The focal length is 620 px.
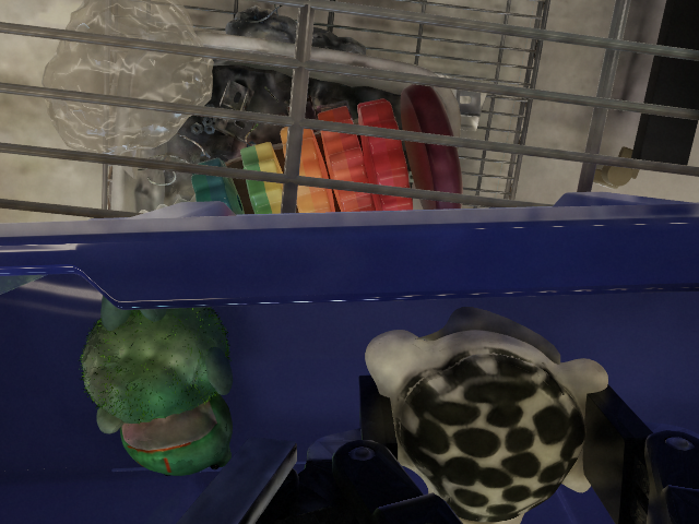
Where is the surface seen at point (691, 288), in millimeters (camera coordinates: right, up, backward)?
(52, -4, -95)

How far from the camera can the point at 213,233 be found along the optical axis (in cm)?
9.0

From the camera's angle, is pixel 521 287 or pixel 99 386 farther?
pixel 99 386

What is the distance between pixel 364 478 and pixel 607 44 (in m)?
0.177

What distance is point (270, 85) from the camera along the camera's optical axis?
73.9 centimetres

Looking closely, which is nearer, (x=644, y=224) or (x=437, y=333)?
(x=644, y=224)

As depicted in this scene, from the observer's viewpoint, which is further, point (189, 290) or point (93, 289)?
point (93, 289)

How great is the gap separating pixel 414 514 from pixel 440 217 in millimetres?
46

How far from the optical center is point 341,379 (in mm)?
231

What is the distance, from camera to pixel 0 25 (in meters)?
0.208

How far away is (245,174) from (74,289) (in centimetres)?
7.2

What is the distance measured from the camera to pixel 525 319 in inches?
8.97

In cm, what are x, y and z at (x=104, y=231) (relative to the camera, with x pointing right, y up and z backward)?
(-3.6, 0.4, -9.2)

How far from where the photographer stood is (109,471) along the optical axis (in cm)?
23.7

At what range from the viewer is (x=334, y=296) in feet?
0.305

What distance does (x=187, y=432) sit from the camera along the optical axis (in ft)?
0.672
